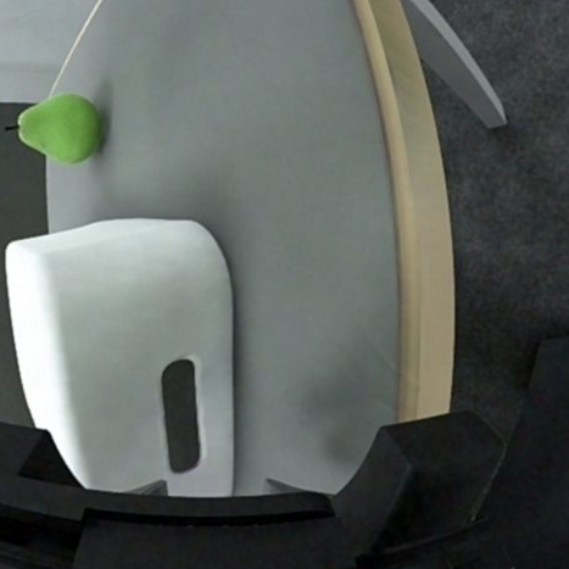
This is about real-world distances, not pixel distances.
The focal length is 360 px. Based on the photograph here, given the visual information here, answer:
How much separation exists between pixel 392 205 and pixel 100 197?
0.980 ft

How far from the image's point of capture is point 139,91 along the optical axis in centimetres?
24.0

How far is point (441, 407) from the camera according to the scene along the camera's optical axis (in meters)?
0.15

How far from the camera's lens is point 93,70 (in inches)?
12.40

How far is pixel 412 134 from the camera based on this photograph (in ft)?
0.41

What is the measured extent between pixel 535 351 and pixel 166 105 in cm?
88.9

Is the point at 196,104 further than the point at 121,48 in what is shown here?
No

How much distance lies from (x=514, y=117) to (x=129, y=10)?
81.0 centimetres

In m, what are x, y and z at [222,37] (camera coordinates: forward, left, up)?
(0.168, 0.030, 0.137)

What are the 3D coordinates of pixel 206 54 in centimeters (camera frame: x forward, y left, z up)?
(17.9, 4.1, 13.4)

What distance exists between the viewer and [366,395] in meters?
0.14

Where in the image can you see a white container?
[70,327]

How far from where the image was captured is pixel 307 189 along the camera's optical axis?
14.8 centimetres

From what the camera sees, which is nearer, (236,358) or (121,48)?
(236,358)

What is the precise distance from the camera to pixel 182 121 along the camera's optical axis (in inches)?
8.03

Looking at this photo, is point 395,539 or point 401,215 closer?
point 395,539

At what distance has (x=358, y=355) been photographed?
14.2cm

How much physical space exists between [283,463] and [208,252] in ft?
0.39

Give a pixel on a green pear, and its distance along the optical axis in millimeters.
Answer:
[45,126], 248 millimeters
